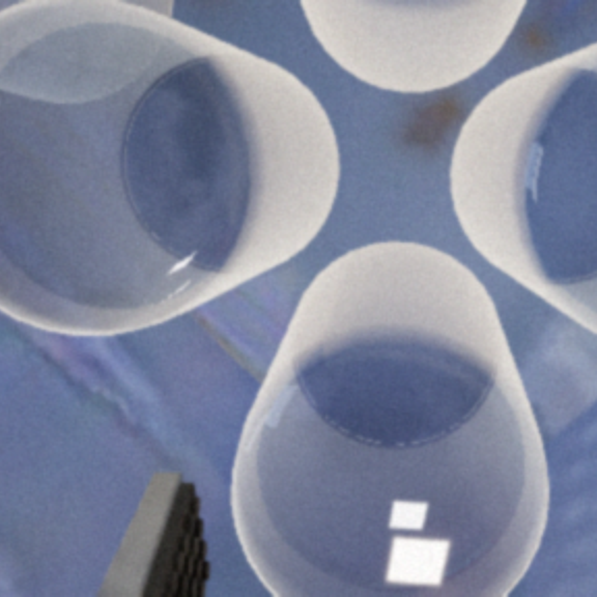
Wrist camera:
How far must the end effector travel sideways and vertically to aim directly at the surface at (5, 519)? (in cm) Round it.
left: 8 cm; down: 1 cm
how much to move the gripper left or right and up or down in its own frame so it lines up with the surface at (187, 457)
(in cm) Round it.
left: 5 cm; down: 4 cm
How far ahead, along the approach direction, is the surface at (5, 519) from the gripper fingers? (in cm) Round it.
1 cm
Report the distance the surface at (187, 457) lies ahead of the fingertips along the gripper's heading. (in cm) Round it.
5 cm
